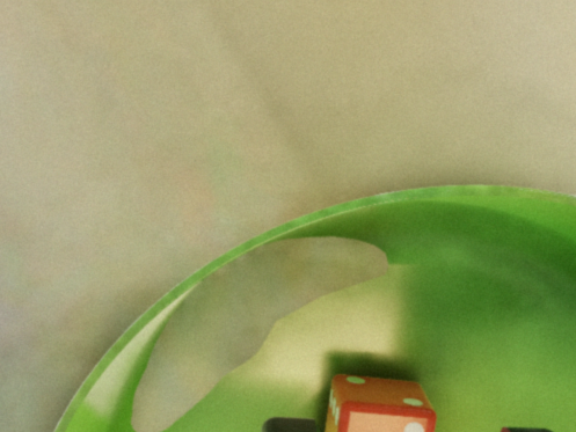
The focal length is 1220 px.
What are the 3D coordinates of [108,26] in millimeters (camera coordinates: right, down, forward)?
(-28, -29, 186)

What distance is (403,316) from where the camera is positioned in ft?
0.684

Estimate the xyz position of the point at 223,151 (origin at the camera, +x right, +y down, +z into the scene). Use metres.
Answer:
(-0.010, -0.010, 0.197)

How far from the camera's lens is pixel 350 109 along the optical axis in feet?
0.659

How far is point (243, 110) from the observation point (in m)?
0.196

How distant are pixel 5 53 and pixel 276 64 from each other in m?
0.043

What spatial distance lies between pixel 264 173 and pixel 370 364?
3.8 centimetres

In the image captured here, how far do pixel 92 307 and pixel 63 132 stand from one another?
0.029m

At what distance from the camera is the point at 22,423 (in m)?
0.198

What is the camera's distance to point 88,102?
18.8cm

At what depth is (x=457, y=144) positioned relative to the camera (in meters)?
0.207

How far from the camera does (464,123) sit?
20.6 centimetres

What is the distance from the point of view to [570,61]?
0.681 feet

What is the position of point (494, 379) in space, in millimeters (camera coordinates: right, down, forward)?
(35, 28, 212)

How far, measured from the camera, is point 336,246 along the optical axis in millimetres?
203
